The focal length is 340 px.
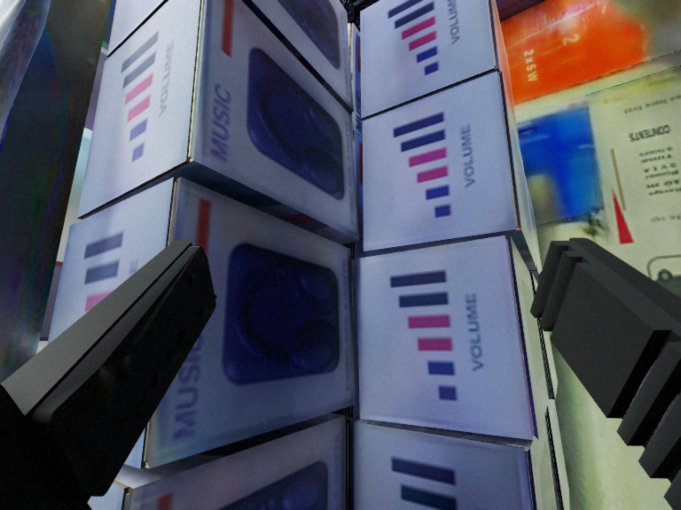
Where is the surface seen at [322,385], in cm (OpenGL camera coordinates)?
(-0.9, -6.8, -17.6)

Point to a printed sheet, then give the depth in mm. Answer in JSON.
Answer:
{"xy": [637, 72], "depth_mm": 365}

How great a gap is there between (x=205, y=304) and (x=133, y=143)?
122 millimetres

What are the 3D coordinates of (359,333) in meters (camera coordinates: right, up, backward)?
(0.012, -0.048, -0.207)

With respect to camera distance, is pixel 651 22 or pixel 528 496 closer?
pixel 528 496

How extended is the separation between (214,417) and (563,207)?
1.325 feet

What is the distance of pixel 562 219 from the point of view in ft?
1.230

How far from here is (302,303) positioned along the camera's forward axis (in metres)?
0.173

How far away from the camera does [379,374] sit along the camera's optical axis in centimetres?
19.5

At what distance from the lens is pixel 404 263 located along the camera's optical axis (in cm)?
20.0

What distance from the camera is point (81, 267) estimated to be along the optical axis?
15.2 cm

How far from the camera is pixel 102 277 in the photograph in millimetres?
139

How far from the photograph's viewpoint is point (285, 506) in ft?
0.505

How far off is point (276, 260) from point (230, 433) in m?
0.073

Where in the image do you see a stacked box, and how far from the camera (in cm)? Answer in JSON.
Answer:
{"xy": [469, 341], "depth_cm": 17.3}

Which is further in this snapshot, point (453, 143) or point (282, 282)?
point (453, 143)

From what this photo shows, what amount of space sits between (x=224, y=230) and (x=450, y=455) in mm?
151

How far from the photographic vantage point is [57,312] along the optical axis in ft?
0.513

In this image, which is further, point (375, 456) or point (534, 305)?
point (375, 456)
